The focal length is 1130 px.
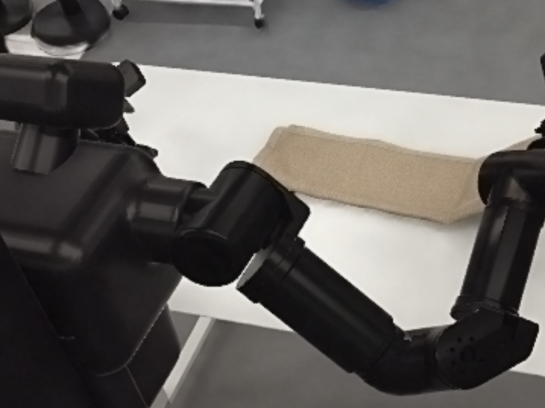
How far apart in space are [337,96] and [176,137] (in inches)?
12.77

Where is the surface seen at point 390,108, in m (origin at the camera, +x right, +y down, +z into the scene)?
(0.227, -0.184, 2.168)

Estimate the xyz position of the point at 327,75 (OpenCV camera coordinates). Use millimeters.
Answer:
(171, -404, 3545)

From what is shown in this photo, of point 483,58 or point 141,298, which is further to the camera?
point 483,58

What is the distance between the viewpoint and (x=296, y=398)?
2707 mm

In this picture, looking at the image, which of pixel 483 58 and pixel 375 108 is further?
pixel 483 58

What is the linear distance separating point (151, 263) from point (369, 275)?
2.072 ft

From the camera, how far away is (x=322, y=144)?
2.12m

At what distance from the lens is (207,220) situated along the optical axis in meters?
1.25

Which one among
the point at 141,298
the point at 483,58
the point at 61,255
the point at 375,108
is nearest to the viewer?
the point at 61,255

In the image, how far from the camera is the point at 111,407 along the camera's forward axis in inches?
54.40

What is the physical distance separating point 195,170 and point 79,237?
36.46 inches

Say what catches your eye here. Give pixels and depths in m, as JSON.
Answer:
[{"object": "long brown towel strip", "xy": [352, 161], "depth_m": 2.070}]

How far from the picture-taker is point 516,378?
8.585 ft

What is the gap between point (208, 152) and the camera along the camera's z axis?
7.160 ft

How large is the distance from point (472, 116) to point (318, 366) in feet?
2.96

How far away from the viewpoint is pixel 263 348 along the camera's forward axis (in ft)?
9.30

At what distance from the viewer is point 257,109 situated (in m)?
2.24
